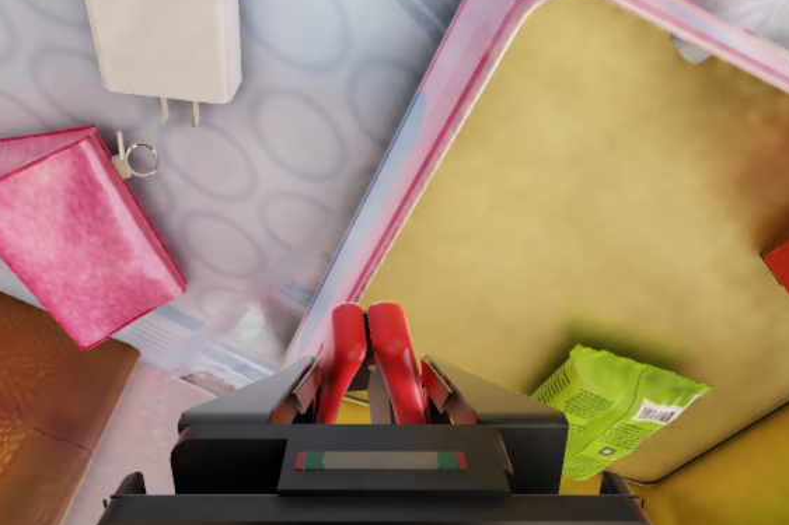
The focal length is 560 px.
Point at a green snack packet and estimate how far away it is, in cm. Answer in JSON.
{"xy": [613, 385], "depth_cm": 29.9}
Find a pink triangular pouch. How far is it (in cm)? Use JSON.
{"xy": [69, 251], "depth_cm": 24.7}
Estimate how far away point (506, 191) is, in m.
0.25
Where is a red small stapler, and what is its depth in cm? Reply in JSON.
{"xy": [395, 395], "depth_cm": 17.9}
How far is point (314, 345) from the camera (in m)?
0.26
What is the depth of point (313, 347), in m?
0.26
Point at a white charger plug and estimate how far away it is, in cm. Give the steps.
Position in the image: (157, 4)
Opposite edges: (92, 34), (239, 27)
Size in pixels = sqrt((239 - 92)^2 + (34 - 27)^2) = 147 px
Physical size: about 5.1 cm
Depth = focal length * physical size / size in pixels = 560 * 5.1 / 147 = 19.4 cm
